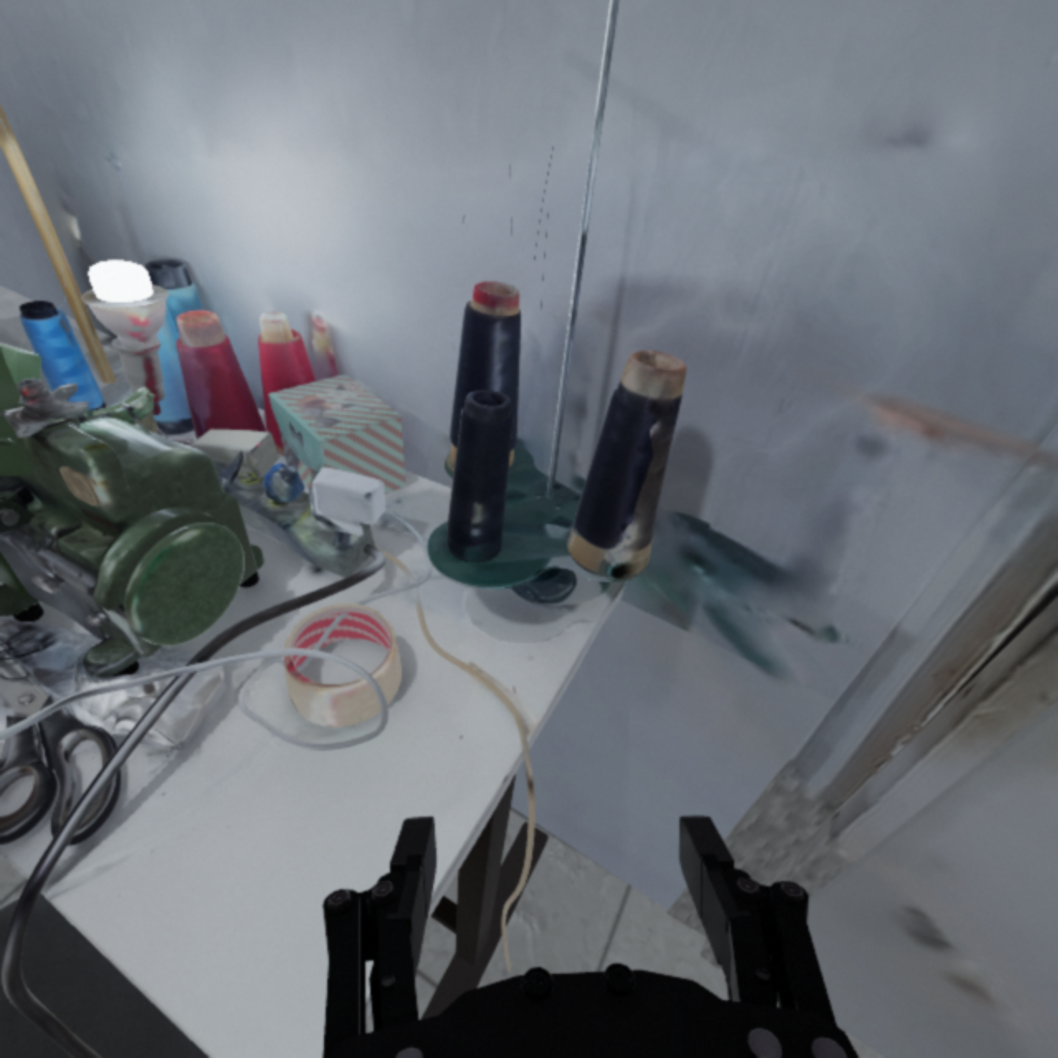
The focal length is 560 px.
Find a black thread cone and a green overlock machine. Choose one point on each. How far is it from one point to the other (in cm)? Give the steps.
Black thread cone: at (473, 462), depth ≈ 41.5 cm
Green overlock machine: at (118, 543), depth ≈ 39.1 cm
Offset across the image ≈ 25.4 cm
Depth offset = 41.5 − 39.1 = 2.4 cm
Straight-line distance = √(offset across the image² + depth offset²) = √(25.4² + 2.4²) = 25.5 cm
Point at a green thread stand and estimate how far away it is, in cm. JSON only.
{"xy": [531, 544], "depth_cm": 49.2}
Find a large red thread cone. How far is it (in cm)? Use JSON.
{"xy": [199, 357], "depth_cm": 62.3}
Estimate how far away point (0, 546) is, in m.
0.45
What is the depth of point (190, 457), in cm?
43.3
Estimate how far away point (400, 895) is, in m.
0.13
